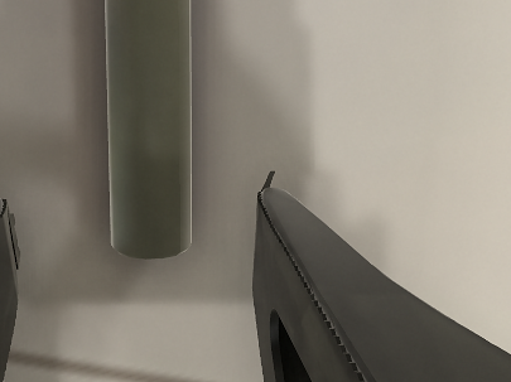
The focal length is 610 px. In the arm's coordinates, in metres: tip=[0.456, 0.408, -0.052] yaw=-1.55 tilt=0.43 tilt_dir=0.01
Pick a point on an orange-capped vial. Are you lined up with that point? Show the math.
Orange-capped vial: at (154, 1)
Going straight down, the gripper lands at: (139, 212)
Error right in the image ~ 0.003 m
Error up in the image ~ 0.034 m
Image right, in the arm's axes = (cos(yaw), sin(yaw)) = (cos(-1.55), sin(-1.55)) = (0.021, -1.000)
Image up, in the arm's axes = (-sin(yaw), cos(yaw)) = (1.000, 0.021)
Move = error right * image right + error up * image up = 0.003 * (0.021, -1.000) + 0.034 * (1.000, 0.021) = (0.034, -0.002) m
Target = tip + move = (0.456, 0.408) + (0.034, -0.002) = (0.490, 0.406) m
Length of the move = sqrt(0.034**2 + (-0.002)**2) = 0.034 m
Lined up (within 0.02 m)? 0.034 >= 0.02, so no
